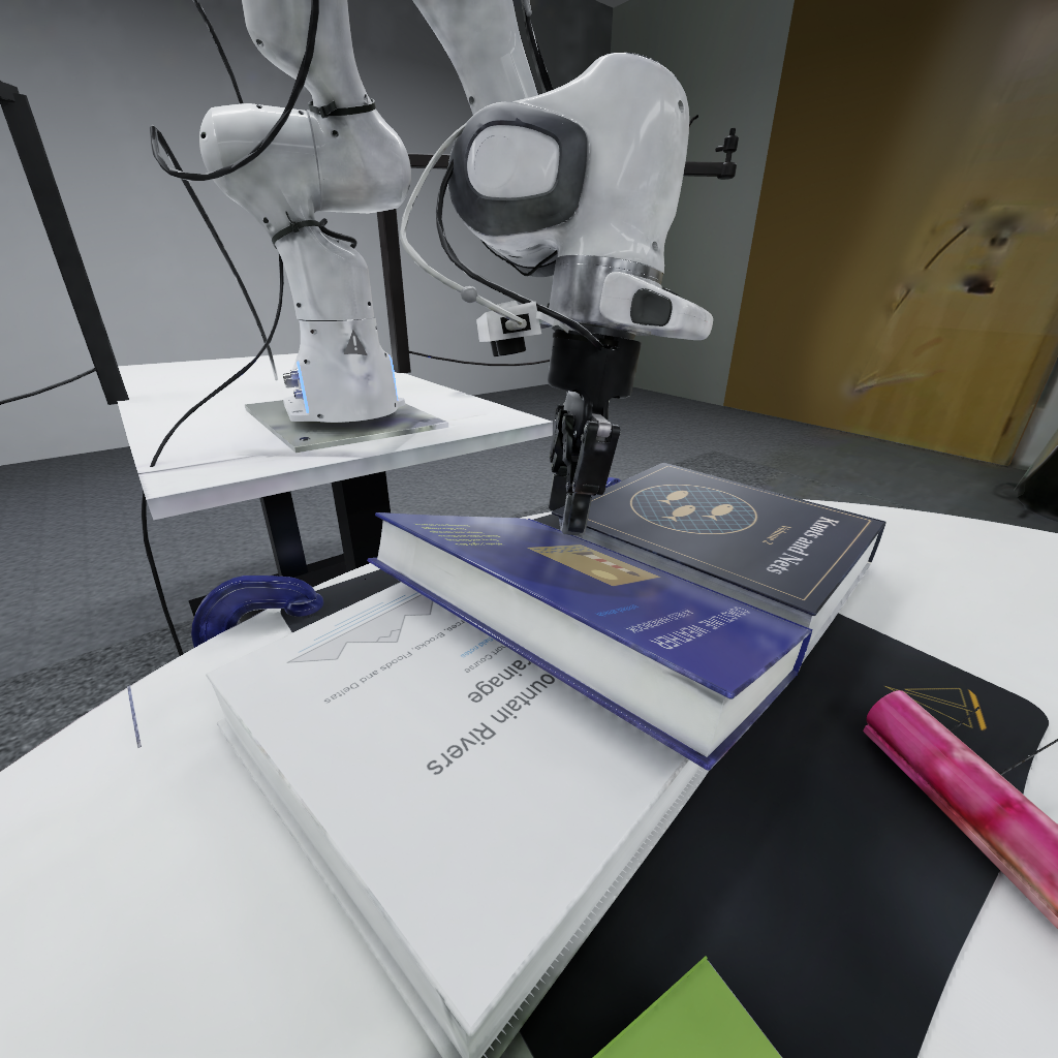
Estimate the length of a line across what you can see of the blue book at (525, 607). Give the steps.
Actual span ≈ 26.6 cm
Edges: (379, 549), (770, 704)
Apparent span = √((770 - 379)² + (704 - 549)²) = 421 px
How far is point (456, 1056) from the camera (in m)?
0.182
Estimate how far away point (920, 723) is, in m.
0.283
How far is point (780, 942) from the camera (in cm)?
21.7
